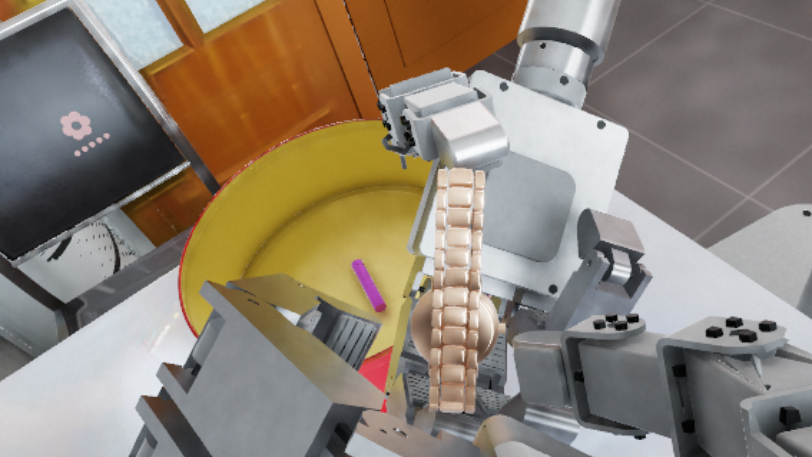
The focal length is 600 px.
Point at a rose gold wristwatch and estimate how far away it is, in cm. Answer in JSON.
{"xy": [463, 318], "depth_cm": 20.8}
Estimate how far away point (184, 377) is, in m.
0.14
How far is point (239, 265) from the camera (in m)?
0.61
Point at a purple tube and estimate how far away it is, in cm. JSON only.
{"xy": [374, 301], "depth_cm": 53.5}
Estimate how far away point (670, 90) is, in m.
1.74
